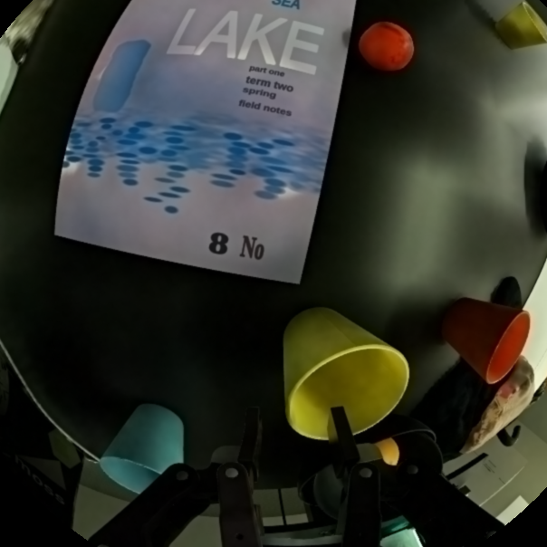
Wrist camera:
[request] What distance is the small red fruit at x=379, y=39 from the camera at?
A) 34 mm
B) 61 mm
C) 19 mm
D) 109 mm
[reply] D
[request] Estimate how far from the lens the yellow cup at x=366, y=394 is.
A) 89 mm
B) 269 mm
C) 155 mm
D) 51 mm
[reply] C
[request] What's the depth of the orange-red cup at x=500, y=348 in this frame?
A) 176 mm
B) 99 mm
[reply] A
[request] Which is at less depth: the surface at x=450, y=162 or the blue cup at x=137, y=444?
A) the blue cup at x=137, y=444
B) the surface at x=450, y=162
[reply] A
[request] I'd like to know the distance between the yellow cup at x=366, y=394 and the small red fruit at x=379, y=39.
A) 267 mm
B) 552 mm
[reply] A
[request] In the actual world, the blue cup at x=137, y=444 is how far from the orange-red cup at x=500, y=348?
A) 1459 mm
B) 179 mm
C) 361 mm
D) 725 mm
[reply] C
[request] What distance is the surface at x=532, y=302 from the camera at?
A) 241 mm
B) 513 mm
[reply] A
